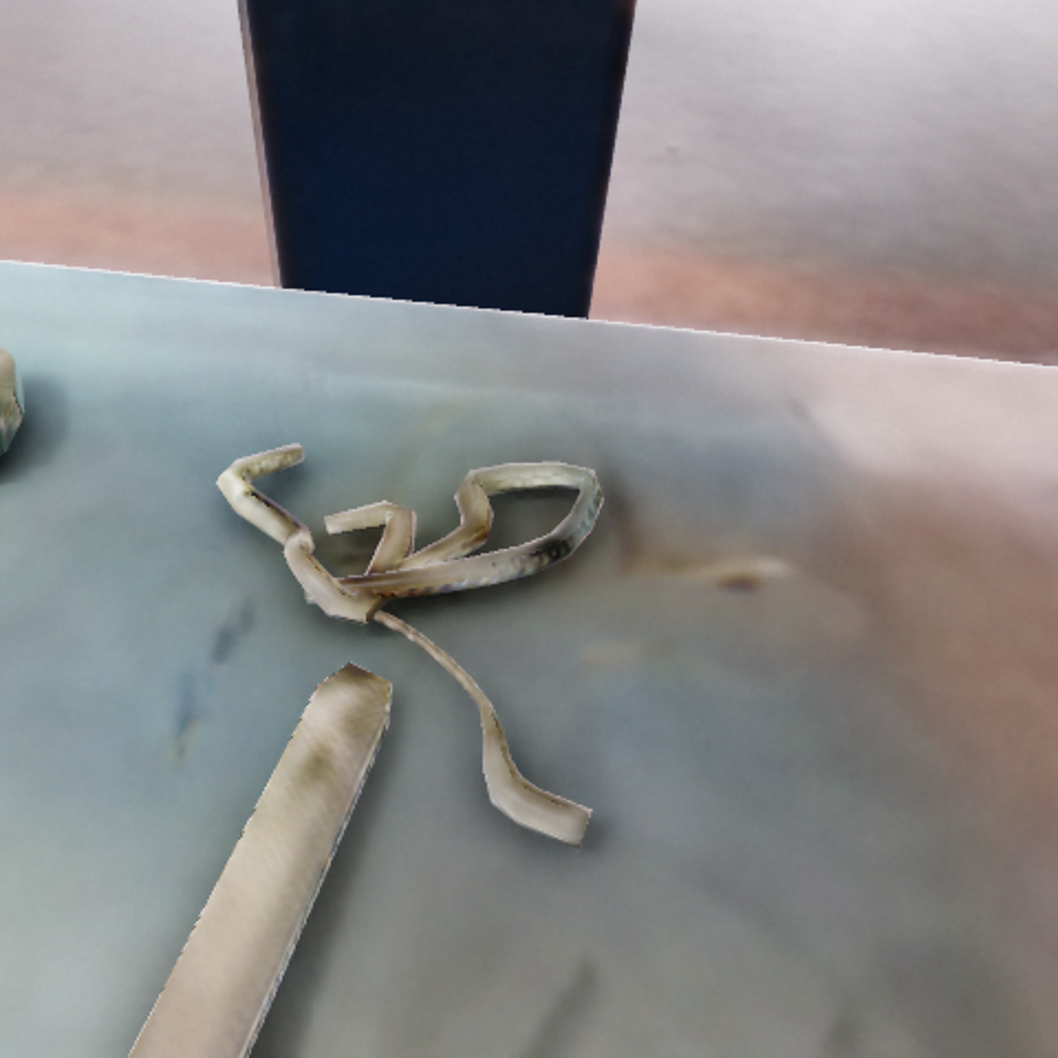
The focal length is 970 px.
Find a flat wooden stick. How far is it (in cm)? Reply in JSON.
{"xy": [184, 1021], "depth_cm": 11.7}
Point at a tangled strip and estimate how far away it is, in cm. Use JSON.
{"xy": [406, 571], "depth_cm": 16.4}
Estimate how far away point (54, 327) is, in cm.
22.1
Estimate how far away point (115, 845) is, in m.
0.140
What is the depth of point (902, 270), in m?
1.296
